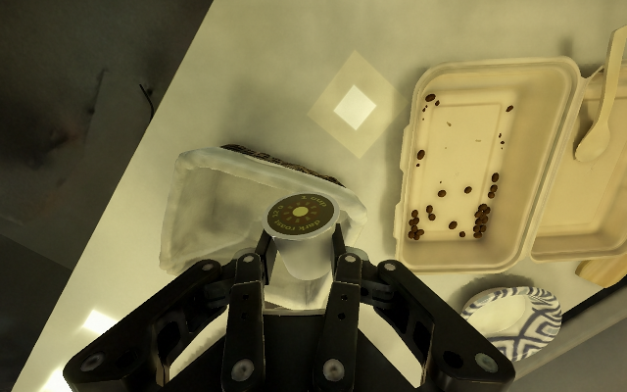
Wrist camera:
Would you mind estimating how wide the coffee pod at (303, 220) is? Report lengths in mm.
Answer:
About 41 mm
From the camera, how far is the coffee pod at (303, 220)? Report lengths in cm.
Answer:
About 14.2 cm
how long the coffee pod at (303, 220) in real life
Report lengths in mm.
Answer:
About 59 mm
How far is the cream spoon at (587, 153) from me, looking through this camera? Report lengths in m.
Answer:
About 0.279 m
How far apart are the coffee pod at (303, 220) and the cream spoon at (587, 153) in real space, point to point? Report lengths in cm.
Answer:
About 36.5 cm
